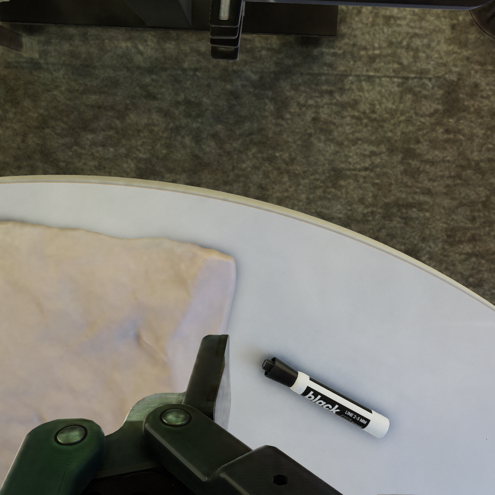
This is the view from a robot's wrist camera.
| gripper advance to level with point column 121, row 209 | 302 millimeters |
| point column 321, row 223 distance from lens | 477 millimeters |
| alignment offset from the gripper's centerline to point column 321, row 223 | 8 millimeters right and 39 millimeters down |
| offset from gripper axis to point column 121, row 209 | 153 millimeters left and 27 millimeters down |
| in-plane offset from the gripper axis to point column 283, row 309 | 21 millimeters left and 112 millimeters down |
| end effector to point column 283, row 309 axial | 306 millimeters |
